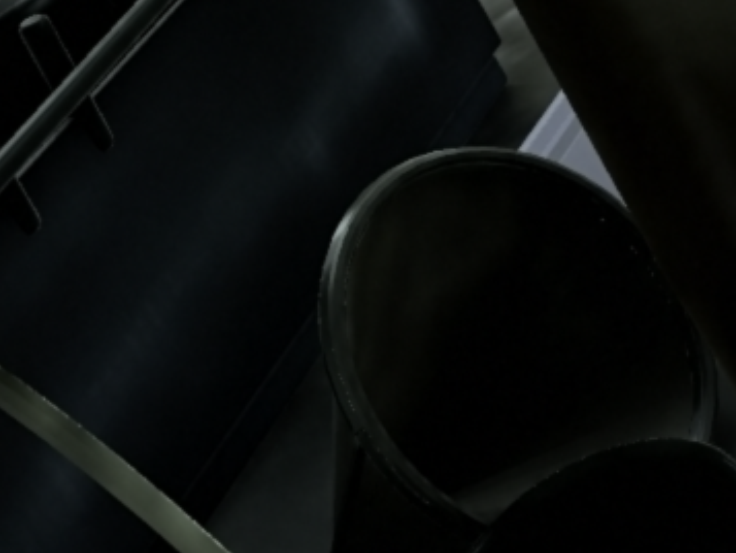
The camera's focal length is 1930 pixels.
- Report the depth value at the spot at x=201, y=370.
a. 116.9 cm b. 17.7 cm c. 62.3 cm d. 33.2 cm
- c. 62.3 cm
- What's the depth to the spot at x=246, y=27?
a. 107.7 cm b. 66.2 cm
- b. 66.2 cm
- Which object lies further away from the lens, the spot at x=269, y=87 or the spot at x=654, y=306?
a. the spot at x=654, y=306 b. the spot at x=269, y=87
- b. the spot at x=269, y=87
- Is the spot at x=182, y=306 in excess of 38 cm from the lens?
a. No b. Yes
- b. Yes
